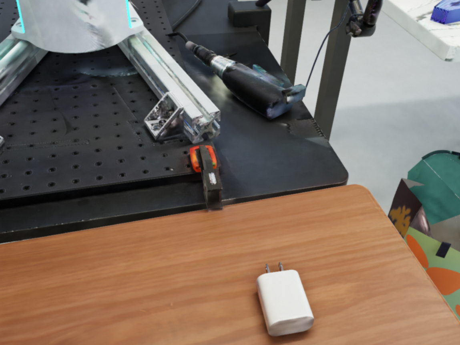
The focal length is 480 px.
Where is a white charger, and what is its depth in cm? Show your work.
Location: (285, 288)
Opposite edges: (276, 271), (293, 333)
Apparent size = √((293 − 276)² + (333 − 271)²) = 64 px
Actual size ≈ 5.2 cm
Depth = focal length × actual size / apparent size = 480 × 5.2 / 64 = 39.0 cm
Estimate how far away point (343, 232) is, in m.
0.494
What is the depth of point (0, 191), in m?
0.516
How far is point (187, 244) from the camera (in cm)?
46.6
